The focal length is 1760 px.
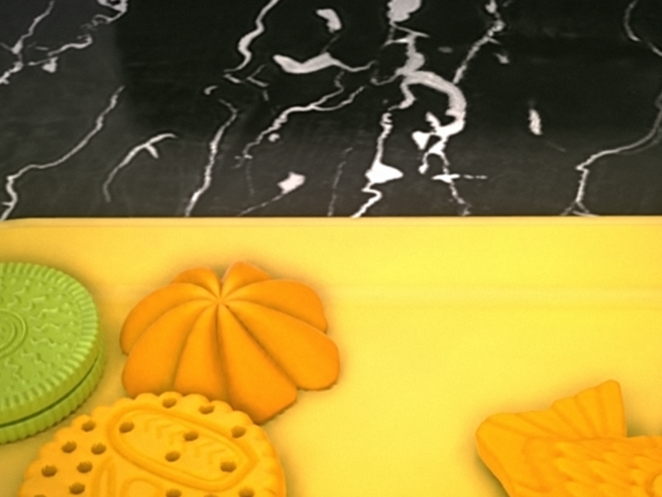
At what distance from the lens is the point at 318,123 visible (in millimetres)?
427

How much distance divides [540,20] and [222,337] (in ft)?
0.495

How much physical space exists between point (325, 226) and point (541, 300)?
0.157ft

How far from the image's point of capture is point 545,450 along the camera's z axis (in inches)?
12.42

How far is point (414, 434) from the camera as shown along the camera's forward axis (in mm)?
340

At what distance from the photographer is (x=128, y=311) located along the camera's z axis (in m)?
0.375

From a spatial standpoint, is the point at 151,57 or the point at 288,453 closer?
the point at 288,453

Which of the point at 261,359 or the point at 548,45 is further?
the point at 548,45

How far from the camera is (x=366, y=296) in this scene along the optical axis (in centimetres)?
37.1

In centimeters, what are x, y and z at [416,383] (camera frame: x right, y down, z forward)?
(1.7, 2.7, 35.1)

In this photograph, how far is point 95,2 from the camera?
1.569 ft

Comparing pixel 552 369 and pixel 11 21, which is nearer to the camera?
pixel 552 369

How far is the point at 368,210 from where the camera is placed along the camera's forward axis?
1.312ft

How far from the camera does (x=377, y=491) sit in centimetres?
33.0

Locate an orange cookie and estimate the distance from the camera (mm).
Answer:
(188,346), 346 mm

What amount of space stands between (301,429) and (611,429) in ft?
0.204

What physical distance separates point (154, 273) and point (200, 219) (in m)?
0.016

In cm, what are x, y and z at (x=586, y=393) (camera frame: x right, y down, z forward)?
(4.7, 2.7, 32.6)
